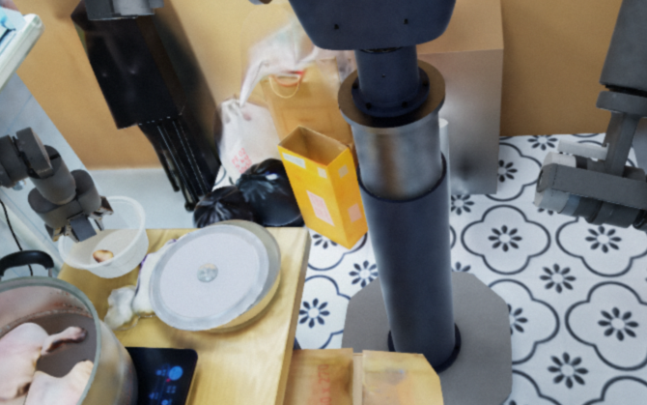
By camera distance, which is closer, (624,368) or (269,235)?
(269,235)

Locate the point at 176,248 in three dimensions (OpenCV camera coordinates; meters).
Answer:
(-0.276, 0.087, 1.120)

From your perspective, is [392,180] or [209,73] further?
[209,73]

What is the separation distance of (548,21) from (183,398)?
1.56m

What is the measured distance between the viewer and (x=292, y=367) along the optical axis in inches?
44.07

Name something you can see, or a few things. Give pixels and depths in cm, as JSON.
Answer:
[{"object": "crumpled tissue", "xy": [125, 317], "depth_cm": 107.4}, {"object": "yellow-orange box", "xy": [323, 184], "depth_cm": 181.4}]

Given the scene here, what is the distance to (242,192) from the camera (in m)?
2.06

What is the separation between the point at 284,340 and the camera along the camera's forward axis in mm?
1009

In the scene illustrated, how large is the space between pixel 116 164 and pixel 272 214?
1.02m

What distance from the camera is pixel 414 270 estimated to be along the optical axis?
1.29 meters

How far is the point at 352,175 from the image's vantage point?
1848mm

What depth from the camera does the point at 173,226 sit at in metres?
2.44

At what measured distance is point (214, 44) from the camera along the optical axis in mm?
2105

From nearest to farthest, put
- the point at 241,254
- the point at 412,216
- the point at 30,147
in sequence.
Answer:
the point at 30,147, the point at 241,254, the point at 412,216

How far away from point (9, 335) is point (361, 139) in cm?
65.9

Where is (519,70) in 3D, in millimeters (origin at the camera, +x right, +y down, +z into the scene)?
(657, -444, 1997)

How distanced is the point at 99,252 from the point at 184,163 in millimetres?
1191

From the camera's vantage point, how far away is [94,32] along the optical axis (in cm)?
185.0
